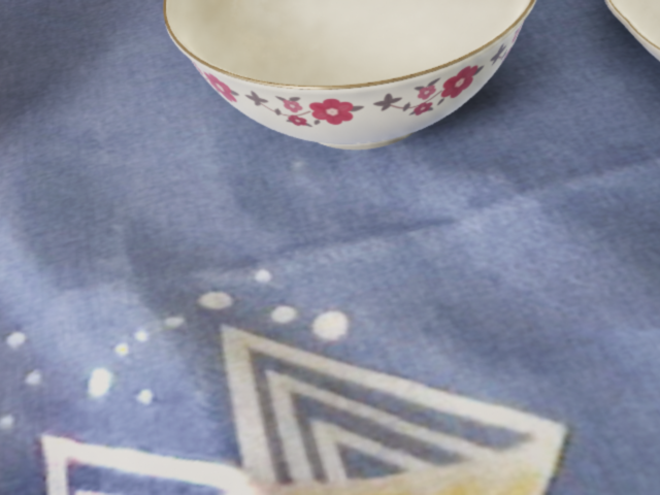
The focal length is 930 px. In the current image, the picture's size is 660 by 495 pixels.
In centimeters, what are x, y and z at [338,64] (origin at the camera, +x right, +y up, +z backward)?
(0.2, 5.0, -25.5)

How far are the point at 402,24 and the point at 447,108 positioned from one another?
0.184 ft

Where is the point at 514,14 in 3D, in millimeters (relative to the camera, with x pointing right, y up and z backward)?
(45, 57, -224)

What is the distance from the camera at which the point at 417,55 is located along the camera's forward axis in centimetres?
25.2

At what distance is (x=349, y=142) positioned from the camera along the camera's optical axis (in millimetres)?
218

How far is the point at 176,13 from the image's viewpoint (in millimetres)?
226

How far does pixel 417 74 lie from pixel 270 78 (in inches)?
2.57

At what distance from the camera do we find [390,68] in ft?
0.824

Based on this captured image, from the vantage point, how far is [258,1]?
256mm

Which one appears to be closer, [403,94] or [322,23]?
[403,94]

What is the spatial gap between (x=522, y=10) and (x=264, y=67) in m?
0.075

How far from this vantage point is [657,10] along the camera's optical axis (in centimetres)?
25.3

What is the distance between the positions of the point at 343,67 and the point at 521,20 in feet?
0.208

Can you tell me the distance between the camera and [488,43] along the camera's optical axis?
0.647ft

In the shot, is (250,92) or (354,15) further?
(354,15)

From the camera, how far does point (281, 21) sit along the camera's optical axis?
0.258 m

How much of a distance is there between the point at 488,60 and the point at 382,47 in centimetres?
5.8

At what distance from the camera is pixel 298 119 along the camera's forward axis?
0.206 m

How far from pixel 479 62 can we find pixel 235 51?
7.4cm

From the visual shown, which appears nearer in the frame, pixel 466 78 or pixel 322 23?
pixel 466 78

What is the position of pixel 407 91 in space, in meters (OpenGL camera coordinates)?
(0.017, 0.033, -0.197)
